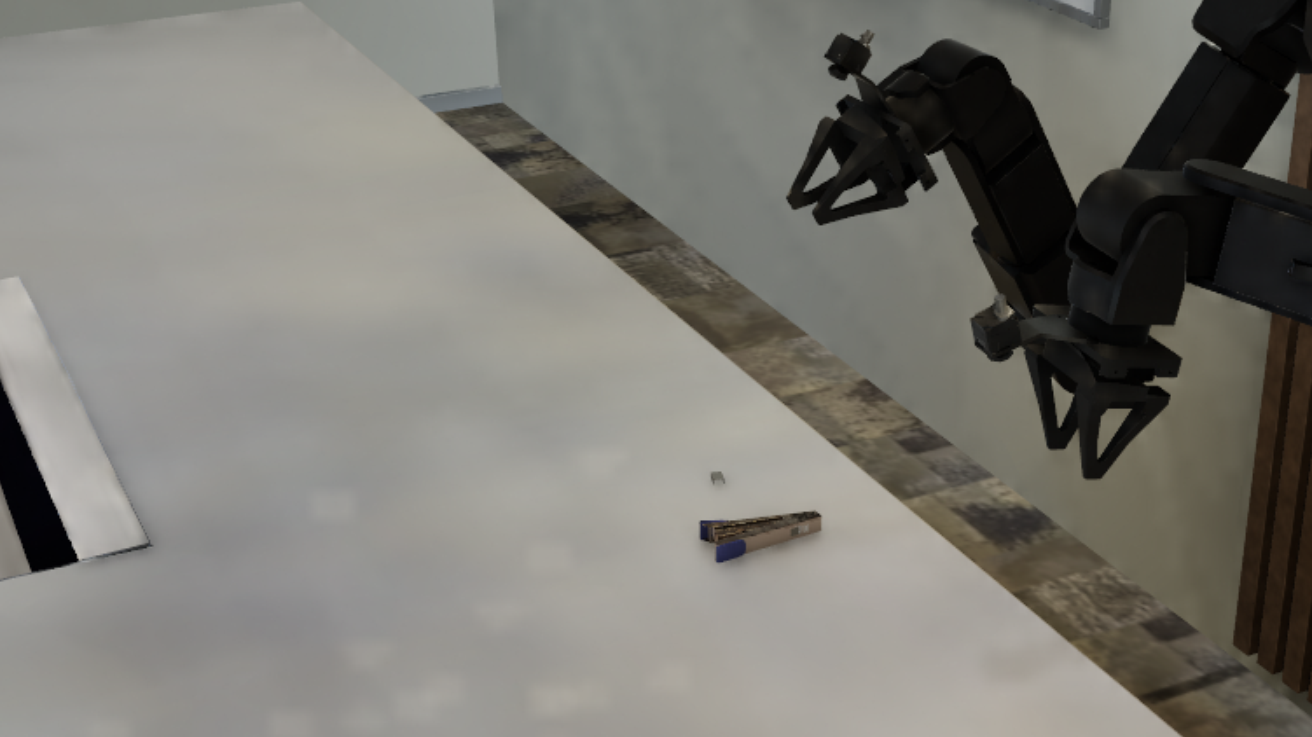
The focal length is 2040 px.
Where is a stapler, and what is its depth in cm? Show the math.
Location: (739, 542)
Endpoints: (709, 541), (818, 531)
Size in the image = √((818 − 709)² + (541 − 531)²) = 109 px
Real size ≈ 8.3 cm
Distance = focal length × real size ÷ size in the image = 2040 × 8.3 ÷ 109 = 155.3 cm
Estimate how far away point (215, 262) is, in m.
2.02
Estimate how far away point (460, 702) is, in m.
1.34
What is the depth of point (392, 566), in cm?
149.9
